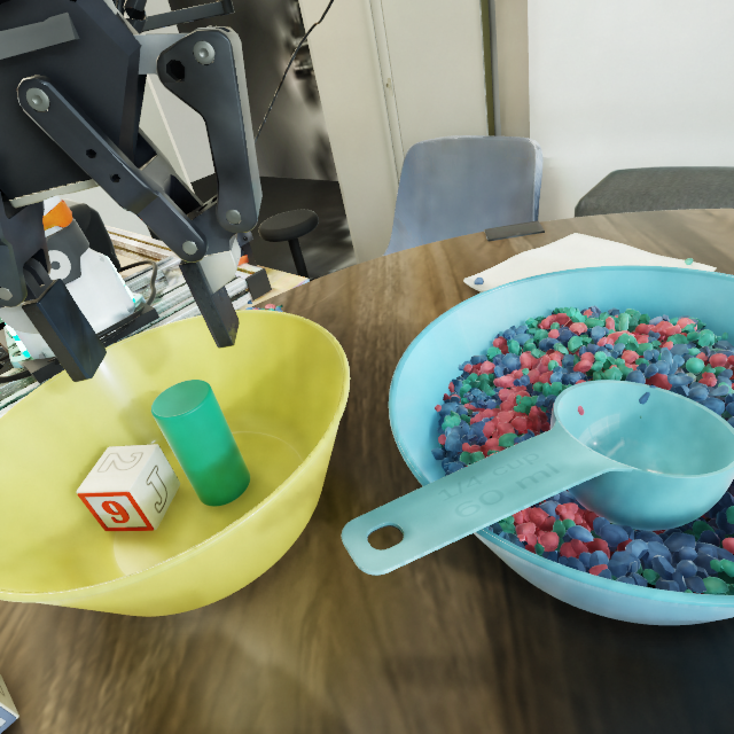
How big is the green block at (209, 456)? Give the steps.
True span ≈ 6.4 cm
Edge pixels: (174, 385), (231, 501)
Span in pixels = sqrt((231 - 174)^2 + (501 - 385)^2) = 129 px
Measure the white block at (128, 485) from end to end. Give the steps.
True span ≈ 4.1 cm
Edge pixels: (128, 446), (128, 531)
Span in pixels = 531 - 446 = 85 px
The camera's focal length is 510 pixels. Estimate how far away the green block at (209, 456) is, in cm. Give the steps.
Distance from the camera = focal length * true span / span in pixels = 510 * 6.4 / 129 = 25.3 cm
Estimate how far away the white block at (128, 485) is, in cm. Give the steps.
Distance from the camera = focal length * true span / span in pixels = 510 * 4.1 / 85 = 24.6 cm
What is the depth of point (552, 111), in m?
1.659
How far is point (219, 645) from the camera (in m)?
0.203
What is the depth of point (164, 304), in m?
0.771
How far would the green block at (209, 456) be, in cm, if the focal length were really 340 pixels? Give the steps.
Distance from the camera = focal length * true span / span in pixels = 340 * 6.4 / 129 = 16.9 cm
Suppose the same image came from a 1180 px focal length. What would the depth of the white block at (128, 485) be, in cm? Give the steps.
Distance from the camera = focal length * true span / span in pixels = 1180 * 4.1 / 85 = 56.9 cm
